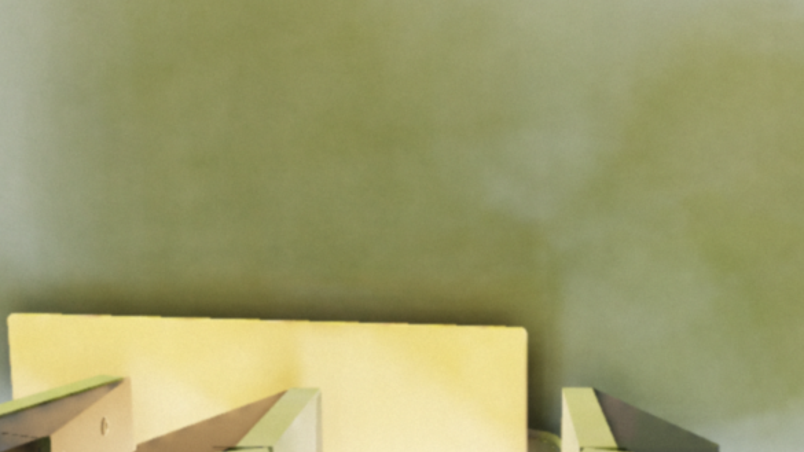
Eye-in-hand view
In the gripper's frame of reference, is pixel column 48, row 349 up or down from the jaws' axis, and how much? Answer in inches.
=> 0.6 inches up
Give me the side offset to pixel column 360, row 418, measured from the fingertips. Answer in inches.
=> 0.8 inches left
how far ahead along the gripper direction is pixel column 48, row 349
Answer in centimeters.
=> 3.1 centimeters
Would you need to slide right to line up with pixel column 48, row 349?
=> No
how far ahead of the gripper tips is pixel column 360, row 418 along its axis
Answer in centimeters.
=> 1.7 centimeters
